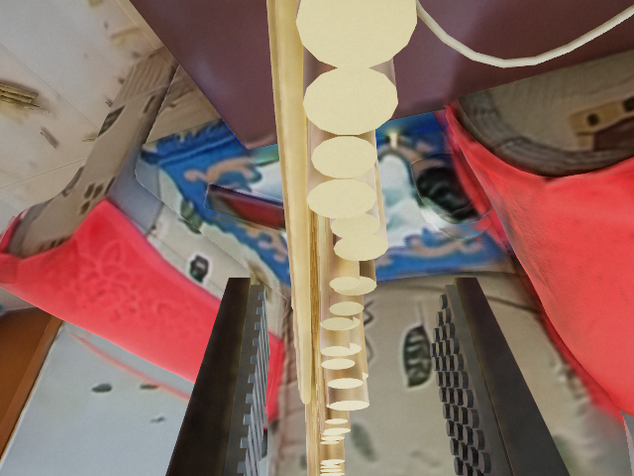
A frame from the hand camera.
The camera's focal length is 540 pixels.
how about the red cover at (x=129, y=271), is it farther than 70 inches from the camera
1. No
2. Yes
1
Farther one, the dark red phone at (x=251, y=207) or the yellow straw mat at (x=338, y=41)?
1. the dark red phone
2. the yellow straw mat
1
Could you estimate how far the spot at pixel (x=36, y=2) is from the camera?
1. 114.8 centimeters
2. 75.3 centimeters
1
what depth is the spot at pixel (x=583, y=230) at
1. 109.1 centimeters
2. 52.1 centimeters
2
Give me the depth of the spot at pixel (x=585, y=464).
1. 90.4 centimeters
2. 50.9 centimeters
1
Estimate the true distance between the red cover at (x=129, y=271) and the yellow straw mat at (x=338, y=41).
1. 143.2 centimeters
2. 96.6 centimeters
2
